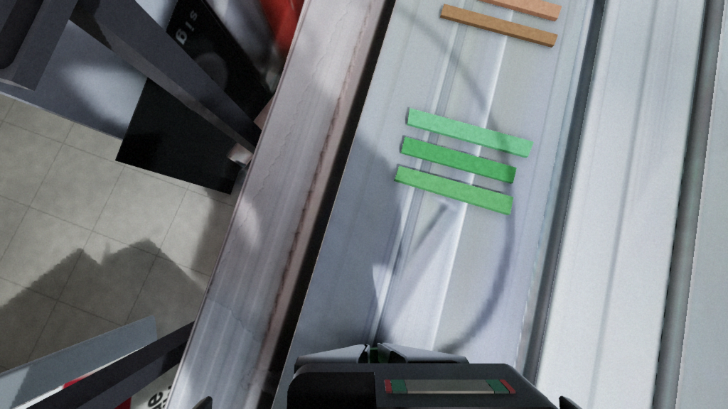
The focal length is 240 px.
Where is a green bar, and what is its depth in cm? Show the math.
Position in the image: (407, 150)
Opposite edges: (402, 144), (514, 175)
Apparent span = sqrt((514 - 402)^2 + (175 - 144)^2) = 116 px
Real span ≈ 7.7 cm
Distance = focal length * real span / apparent span = 240 * 7.7 / 116 = 15.9 cm
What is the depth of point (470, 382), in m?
0.07
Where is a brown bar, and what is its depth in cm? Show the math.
Position in the image: (468, 20)
Opposite edges: (441, 10), (555, 41)
Apparent span = sqrt((555 - 441)^2 + (41 - 10)^2) = 118 px
Real span ≈ 8.4 cm
Distance = focal length * real span / apparent span = 240 * 8.4 / 118 = 17.1 cm
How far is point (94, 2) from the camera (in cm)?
21.3
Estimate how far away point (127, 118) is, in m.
0.70
